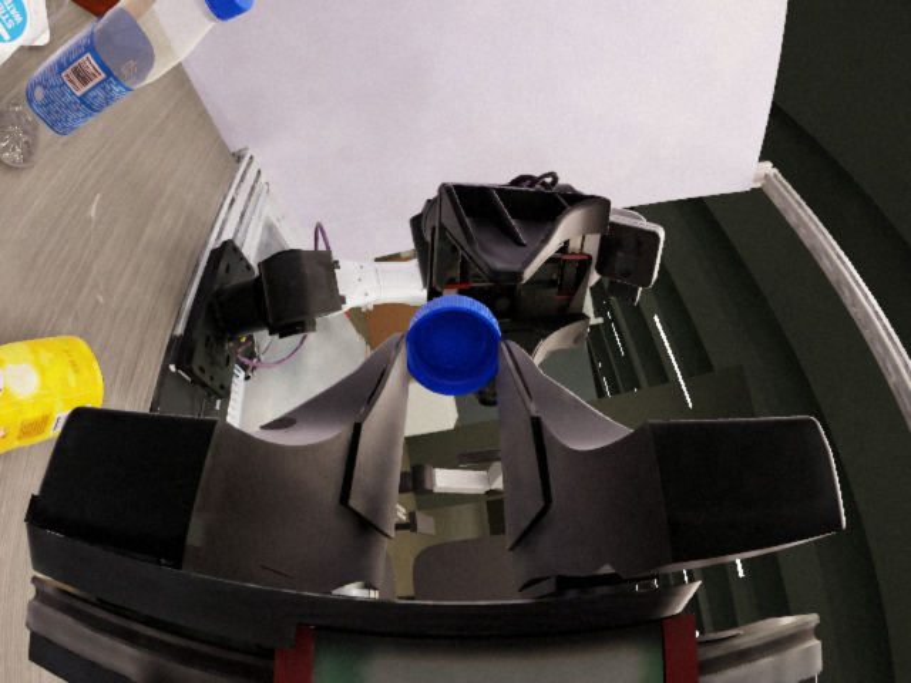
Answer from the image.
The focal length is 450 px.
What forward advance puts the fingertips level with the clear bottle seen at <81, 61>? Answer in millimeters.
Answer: 153
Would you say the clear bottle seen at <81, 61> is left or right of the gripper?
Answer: left
